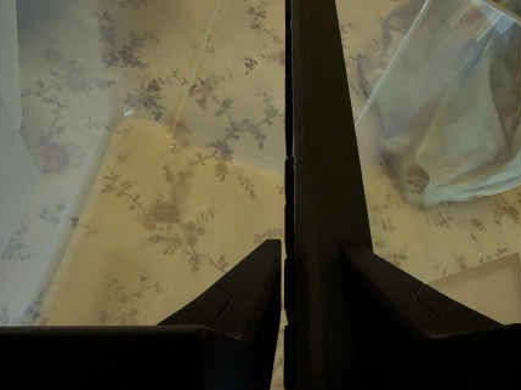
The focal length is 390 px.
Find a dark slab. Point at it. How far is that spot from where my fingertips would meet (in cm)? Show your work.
Where the fingertips would meet: at (302, 256), depth ≈ 11.1 cm
Dark slab: at (321, 366), depth ≈ 8.3 cm
Ahead = object depth - fingertip depth = 8.3 - 11.1 = -2.8 cm
Right of the fingertips ≈ 0.3 cm
Down from the fingertips ≈ 2.1 cm
Distance = sqrt(ahead^2 + right^2 + down^2) = sqrt((-2.8)^2 + 0.3^2 + 2.1^2) = 3.5 cm
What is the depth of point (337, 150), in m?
0.12
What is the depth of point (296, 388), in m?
0.08
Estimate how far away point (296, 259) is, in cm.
10.2
